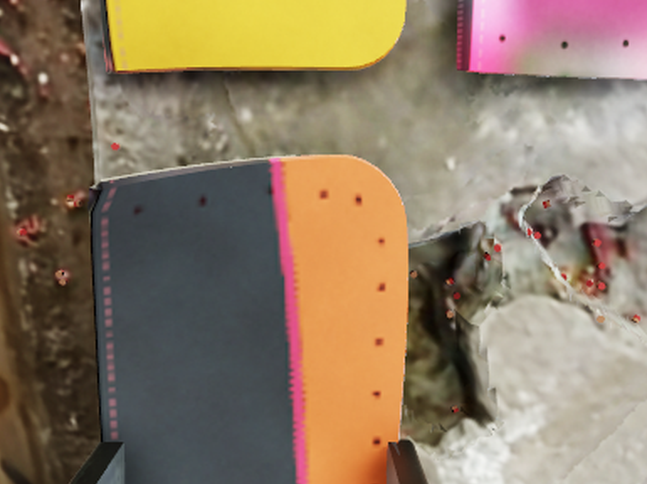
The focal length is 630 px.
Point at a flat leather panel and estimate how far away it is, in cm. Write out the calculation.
Position in the image: (192, 276)
Edges: (99, 397), (403, 381)
Apparent span = sqrt((403 - 99)^2 + (397 - 381)^2) = 304 px
Real span: about 7.1 cm
Distance from the camera = focal length * real span / apparent span = 630 * 7.1 / 304 = 14.7 cm
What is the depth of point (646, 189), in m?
0.159
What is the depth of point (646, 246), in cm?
17.1
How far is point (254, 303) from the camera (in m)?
0.142
